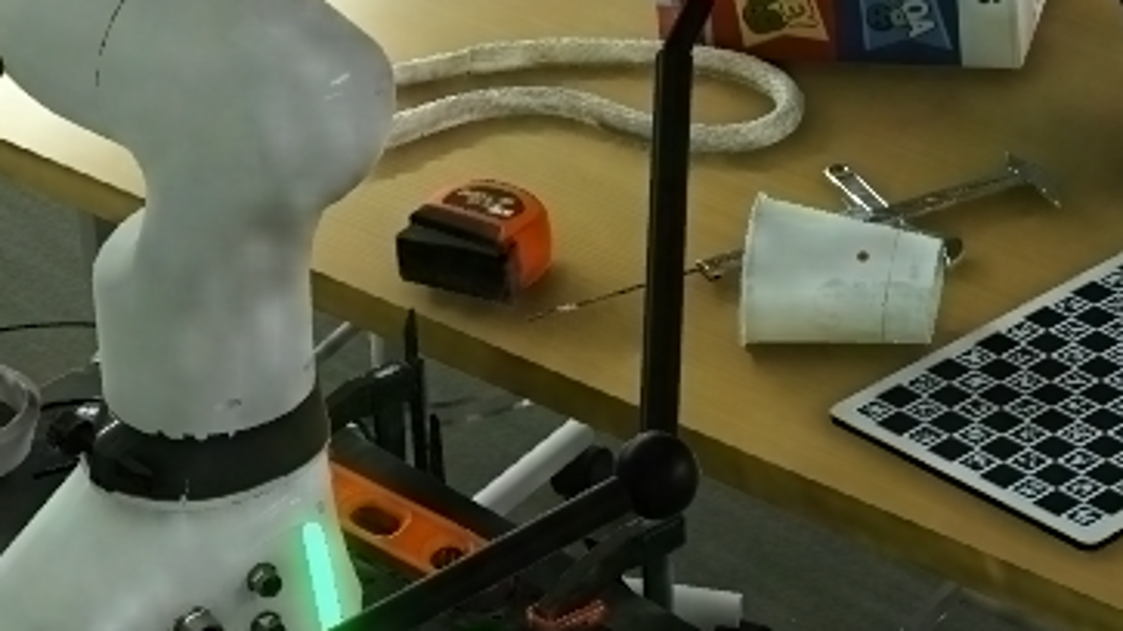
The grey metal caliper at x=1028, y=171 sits 10 ft from the camera.
